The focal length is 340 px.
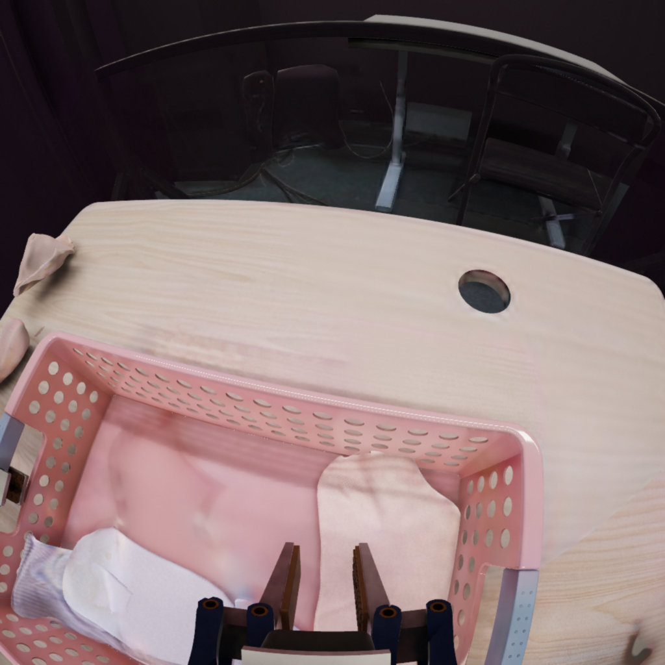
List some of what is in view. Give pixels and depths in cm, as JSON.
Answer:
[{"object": "pinkish-beige sock", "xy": [45, 254], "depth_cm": 30.2}, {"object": "pale blue sock", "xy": [175, 598], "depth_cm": 15.1}, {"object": "pink basket", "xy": [228, 498], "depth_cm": 19.5}]

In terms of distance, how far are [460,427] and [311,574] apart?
0.415 ft

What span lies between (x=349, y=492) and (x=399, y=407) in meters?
0.081

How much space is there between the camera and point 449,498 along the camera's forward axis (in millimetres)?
190

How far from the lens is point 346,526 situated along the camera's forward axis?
180mm

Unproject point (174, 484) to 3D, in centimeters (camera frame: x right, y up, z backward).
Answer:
(-10.6, -10.3, -19.9)

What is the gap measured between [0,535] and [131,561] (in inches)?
3.75

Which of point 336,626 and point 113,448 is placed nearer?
point 336,626

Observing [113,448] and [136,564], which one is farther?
[113,448]

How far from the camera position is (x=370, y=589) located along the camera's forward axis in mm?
112

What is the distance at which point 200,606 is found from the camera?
0.089 meters

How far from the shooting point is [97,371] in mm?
200

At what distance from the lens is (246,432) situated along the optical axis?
0.717 ft

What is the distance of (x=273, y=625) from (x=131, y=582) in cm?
14.7

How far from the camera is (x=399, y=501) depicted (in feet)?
0.597

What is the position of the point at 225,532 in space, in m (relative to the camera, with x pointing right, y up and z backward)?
(-0.067, -0.125, -0.183)

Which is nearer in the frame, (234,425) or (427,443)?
(427,443)

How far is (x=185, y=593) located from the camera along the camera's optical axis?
0.154m
